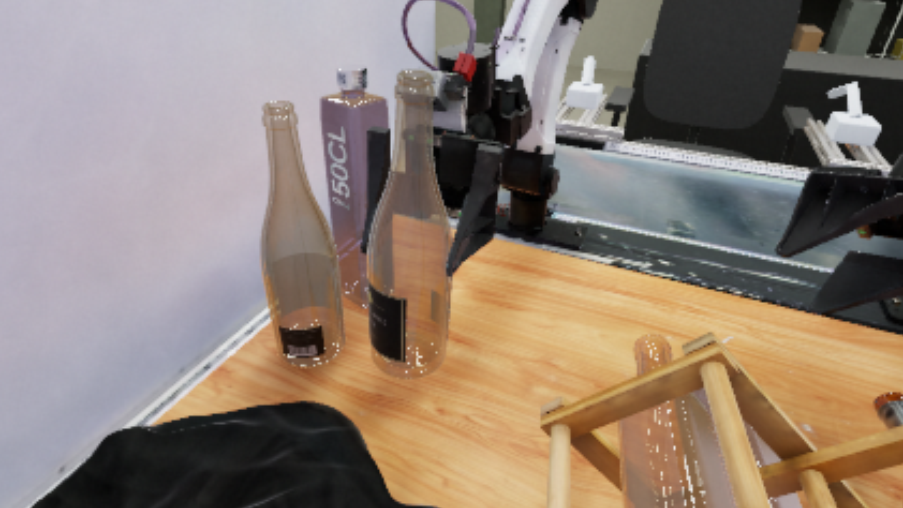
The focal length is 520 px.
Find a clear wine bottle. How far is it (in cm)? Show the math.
Position in the image: (417, 251)
Edges: (371, 225), (450, 225)
Size in pixels = 450 − 371 = 79 px
Physical size ≈ 7.1 cm
Distance = focal length × physical size / size in pixels = 520 × 7.1 / 79 = 46.7 cm
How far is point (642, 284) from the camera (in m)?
0.770
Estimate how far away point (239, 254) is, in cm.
70.6
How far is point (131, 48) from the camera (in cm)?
50.8
